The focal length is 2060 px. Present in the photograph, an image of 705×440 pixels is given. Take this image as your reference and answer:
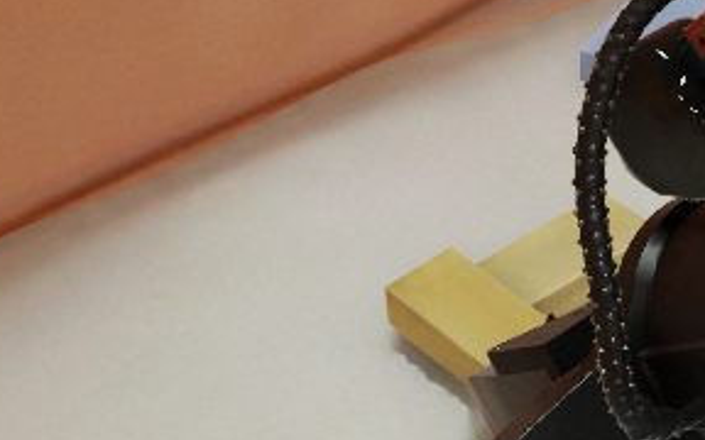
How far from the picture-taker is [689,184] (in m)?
0.49

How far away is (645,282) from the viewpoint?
0.51 m

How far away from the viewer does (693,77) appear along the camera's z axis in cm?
48.6

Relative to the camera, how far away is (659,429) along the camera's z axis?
457 mm

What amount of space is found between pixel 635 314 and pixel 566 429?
3.3cm

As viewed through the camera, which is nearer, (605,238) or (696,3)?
(605,238)

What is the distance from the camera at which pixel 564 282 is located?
651mm

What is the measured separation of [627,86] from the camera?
49.2 cm

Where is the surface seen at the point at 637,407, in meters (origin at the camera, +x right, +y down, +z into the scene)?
(0.063, 0.041, 0.453)

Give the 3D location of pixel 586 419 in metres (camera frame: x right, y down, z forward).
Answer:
(0.057, 0.048, 0.499)

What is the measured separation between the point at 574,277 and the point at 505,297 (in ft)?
0.10

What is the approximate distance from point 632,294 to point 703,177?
37 mm

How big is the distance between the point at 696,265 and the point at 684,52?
0.05 metres

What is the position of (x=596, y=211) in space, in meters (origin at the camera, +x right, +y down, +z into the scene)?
(0.053, -0.002, 0.452)

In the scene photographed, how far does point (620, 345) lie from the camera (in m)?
0.45

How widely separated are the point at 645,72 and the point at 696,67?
0.040 feet

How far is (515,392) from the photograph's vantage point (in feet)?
1.80

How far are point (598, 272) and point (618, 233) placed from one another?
22.1cm

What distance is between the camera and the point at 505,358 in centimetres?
54.1
